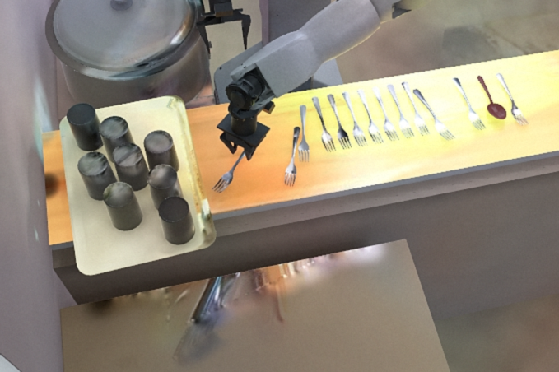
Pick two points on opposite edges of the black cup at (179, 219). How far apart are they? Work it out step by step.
Real size ≈ 6.6 cm
Opposite edges: (161, 224), (191, 216)
Size in pixels = √((191 - 161)² + (224 - 216)²) = 31 px
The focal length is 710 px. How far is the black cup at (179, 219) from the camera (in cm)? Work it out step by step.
Distance = focal length · real size / size in pixels = 710 · 6.6 / 31 = 151.2 cm
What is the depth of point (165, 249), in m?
1.559
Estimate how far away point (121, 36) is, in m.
1.773
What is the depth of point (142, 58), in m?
1.770
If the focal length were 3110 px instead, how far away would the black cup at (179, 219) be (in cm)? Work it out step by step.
Distance = focal length · real size / size in pixels = 3110 · 6.6 / 31 = 662.1 cm
